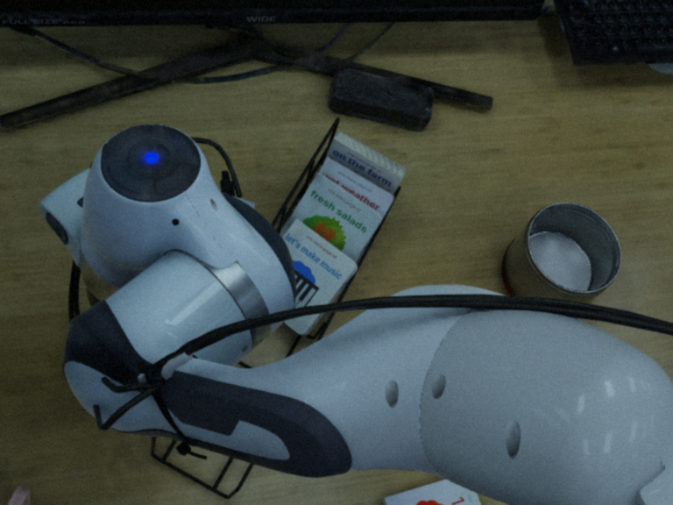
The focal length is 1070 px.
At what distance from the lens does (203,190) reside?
74.8cm

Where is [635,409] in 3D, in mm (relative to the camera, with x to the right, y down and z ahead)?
(144, 76, 517)

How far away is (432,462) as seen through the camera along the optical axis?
583mm

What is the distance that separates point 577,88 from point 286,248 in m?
0.75

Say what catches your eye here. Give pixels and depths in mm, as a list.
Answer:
- round metal container [558,266]: 1265 mm
- black wire rack [318,150]: 1159 mm
- white booklet [335,171]: 1198 mm

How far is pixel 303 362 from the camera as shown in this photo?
0.62 m

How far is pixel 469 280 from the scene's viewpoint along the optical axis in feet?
4.13

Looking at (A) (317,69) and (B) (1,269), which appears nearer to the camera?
(B) (1,269)

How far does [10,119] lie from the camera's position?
1203 millimetres

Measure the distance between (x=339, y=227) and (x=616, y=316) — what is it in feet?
2.09

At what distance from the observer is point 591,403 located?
1.687 feet

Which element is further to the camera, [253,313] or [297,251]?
[297,251]

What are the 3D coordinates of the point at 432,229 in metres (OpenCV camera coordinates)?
(0.114, -0.028, 1.279)

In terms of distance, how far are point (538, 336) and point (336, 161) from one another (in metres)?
0.67

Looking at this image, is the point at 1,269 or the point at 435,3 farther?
the point at 435,3

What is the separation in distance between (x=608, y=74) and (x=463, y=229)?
1.111ft

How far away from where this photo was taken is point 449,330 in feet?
1.89

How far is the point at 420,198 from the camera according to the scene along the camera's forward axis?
129.4cm
